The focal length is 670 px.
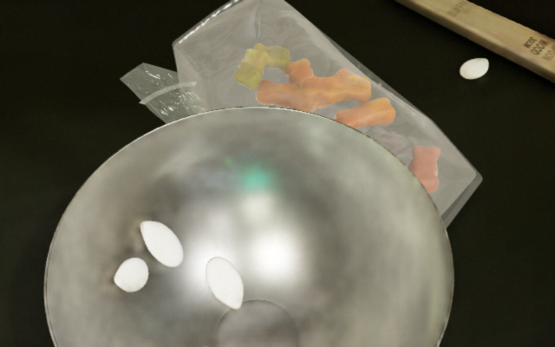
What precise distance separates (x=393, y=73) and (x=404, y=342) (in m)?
0.162

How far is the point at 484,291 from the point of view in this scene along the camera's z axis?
26.0cm

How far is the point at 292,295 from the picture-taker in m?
0.256

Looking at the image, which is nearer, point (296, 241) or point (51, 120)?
point (296, 241)

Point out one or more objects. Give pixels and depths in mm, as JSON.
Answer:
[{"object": "loose seed", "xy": [471, 67], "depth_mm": 335}]

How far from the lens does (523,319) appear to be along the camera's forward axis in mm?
252

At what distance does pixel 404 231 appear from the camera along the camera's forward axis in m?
0.231

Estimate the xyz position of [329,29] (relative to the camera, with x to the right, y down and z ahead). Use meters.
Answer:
(0.028, -0.077, 0.360)

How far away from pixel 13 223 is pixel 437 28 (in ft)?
0.766

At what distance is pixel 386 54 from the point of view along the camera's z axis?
34.7 cm

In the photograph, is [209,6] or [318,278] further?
[209,6]

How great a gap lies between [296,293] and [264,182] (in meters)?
0.044

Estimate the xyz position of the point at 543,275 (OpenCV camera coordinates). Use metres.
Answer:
(0.105, 0.040, 0.264)

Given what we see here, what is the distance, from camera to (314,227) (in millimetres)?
257

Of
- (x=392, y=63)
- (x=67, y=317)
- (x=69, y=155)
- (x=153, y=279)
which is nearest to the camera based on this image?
(x=67, y=317)

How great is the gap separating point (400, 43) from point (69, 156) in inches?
6.94

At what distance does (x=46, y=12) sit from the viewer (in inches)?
14.62

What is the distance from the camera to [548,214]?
0.282 metres
